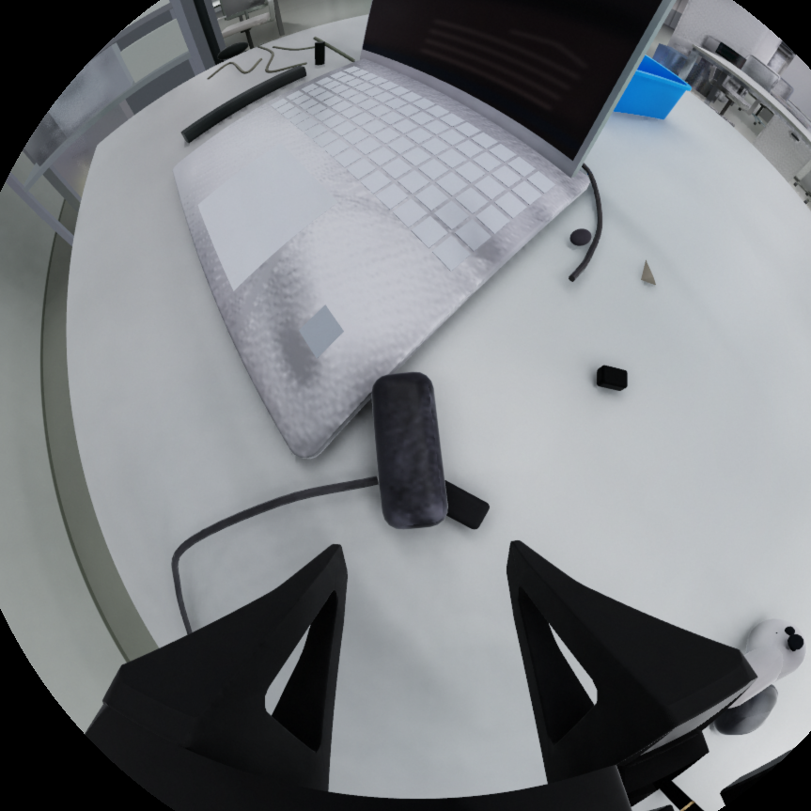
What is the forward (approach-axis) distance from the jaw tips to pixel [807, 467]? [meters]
Approximately 0.063 m.
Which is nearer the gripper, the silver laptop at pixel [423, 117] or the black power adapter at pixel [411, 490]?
The black power adapter.
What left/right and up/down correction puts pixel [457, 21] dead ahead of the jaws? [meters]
0.031 m to the right, 0.378 m up.
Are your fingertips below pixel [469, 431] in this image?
Yes.
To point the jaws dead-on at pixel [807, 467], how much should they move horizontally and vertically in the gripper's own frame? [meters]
0.372 m to the right, 0.047 m down.
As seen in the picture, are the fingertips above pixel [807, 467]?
No.
